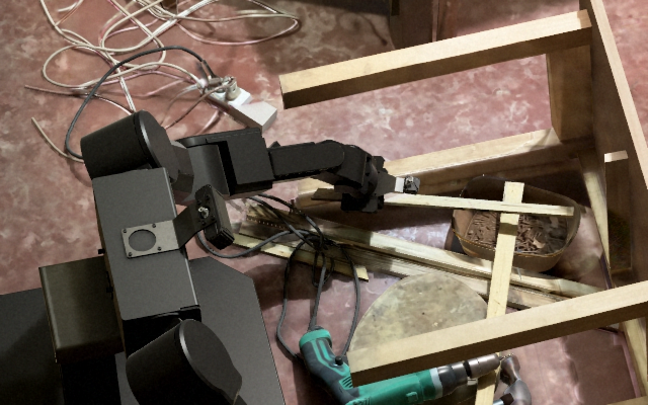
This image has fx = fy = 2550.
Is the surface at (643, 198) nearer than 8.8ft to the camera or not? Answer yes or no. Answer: No
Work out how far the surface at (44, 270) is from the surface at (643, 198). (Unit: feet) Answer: The actual distance between the surface at (44, 270) and the surface at (643, 198) is close to 3ft.
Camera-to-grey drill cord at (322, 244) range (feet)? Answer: From where the picture was taken, the grey drill cord at (322, 244) is about 15ft away.
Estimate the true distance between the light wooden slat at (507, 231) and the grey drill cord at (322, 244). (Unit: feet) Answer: The light wooden slat at (507, 231) and the grey drill cord at (322, 244) sit about 1ft from each other.
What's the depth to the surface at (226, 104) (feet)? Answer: The depth of the surface at (226, 104) is 16ft.
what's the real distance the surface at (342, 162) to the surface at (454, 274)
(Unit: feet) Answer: The 3D distance between the surface at (342, 162) and the surface at (454, 274) comes to 1ft.
